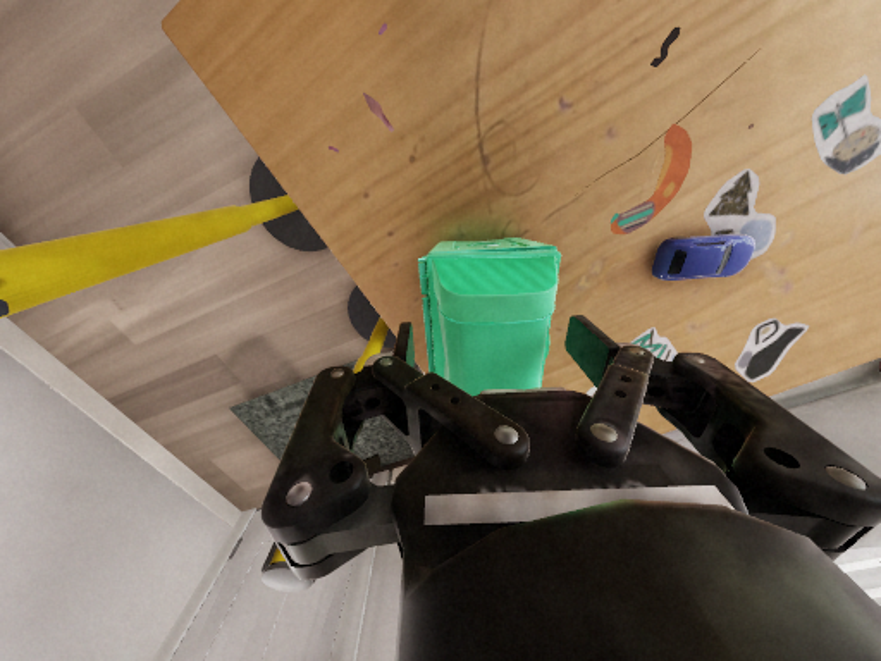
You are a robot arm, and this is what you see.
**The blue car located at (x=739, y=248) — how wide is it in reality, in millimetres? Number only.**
30

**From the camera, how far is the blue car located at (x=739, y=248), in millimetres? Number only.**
208

